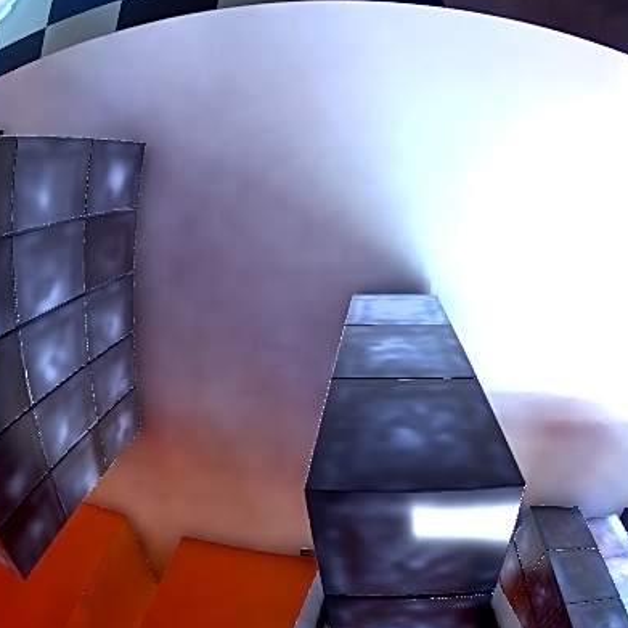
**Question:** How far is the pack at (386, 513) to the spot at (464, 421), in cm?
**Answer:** 3.1 cm

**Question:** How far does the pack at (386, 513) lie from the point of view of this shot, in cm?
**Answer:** 7.0 cm

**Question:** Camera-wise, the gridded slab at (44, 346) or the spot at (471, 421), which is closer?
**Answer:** the spot at (471, 421)

